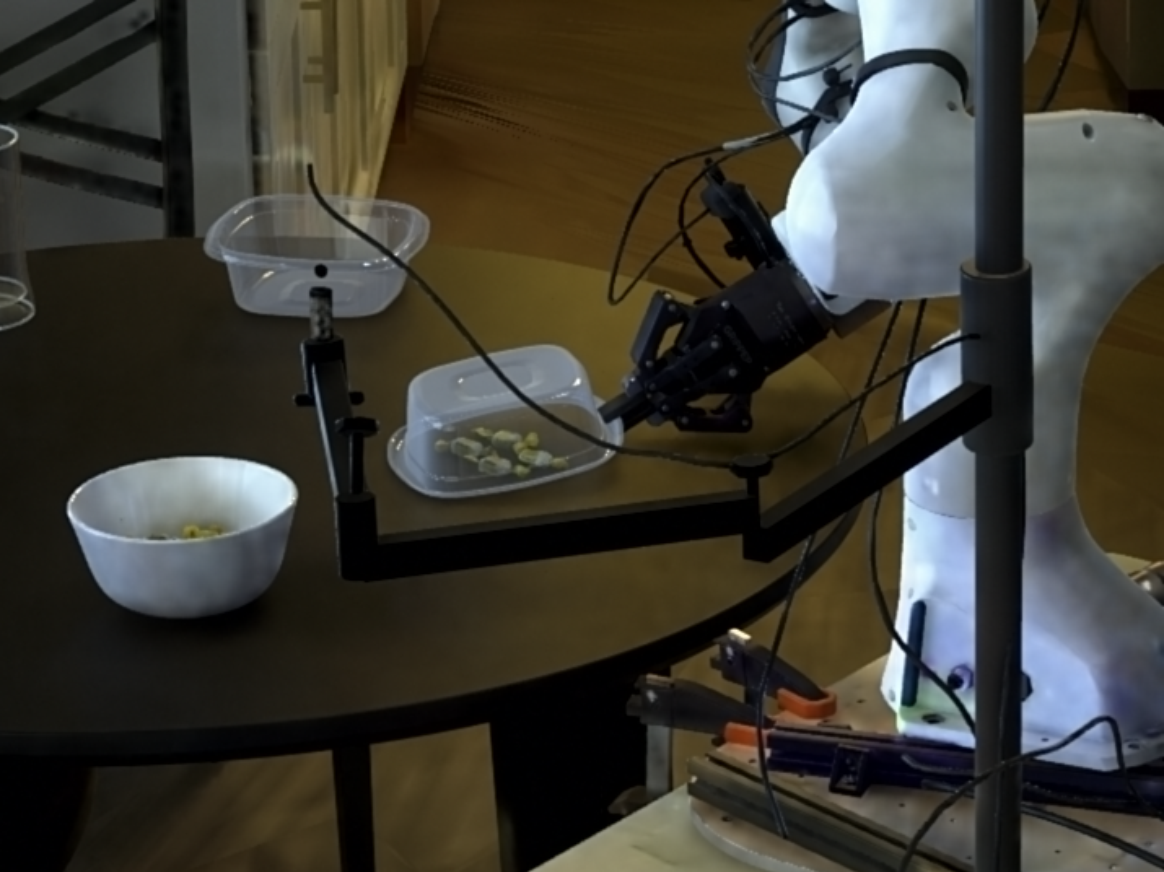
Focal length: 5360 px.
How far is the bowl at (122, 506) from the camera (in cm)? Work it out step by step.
Actual size ~ 14.7 cm
Edge pixels: (78, 537), (287, 537)
Size in pixels = 287 - 78 = 209 px
Distance from the camera = focal length * actual size / size in pixels = 5360 * 14.7 / 209 = 377.0 cm
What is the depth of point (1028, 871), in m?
3.34
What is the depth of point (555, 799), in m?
3.75
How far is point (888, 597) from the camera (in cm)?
571.7
